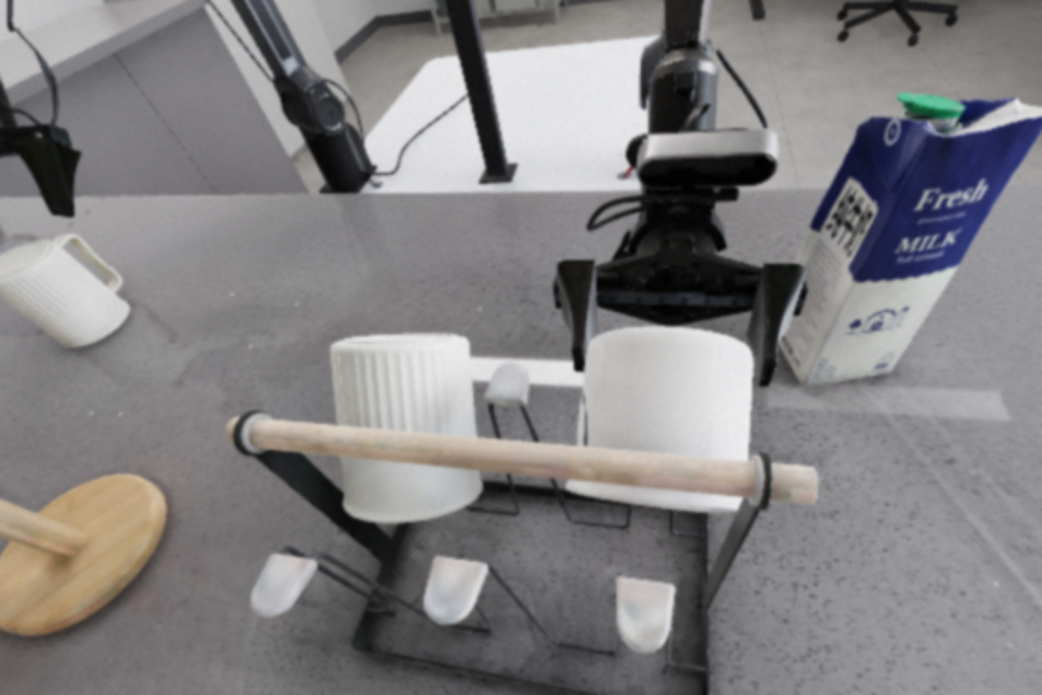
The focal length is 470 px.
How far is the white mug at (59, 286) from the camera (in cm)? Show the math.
True span ≈ 10.8 cm
Opposite edges: (33, 321), (90, 247)
Span in the image = √((90 − 33)² + (321 − 247)²) = 93 px
Depth = focal length × true span ÷ span in the image = 470 × 10.8 ÷ 93 = 54.6 cm
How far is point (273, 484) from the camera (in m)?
0.409
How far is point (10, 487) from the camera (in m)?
0.446
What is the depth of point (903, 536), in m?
0.316
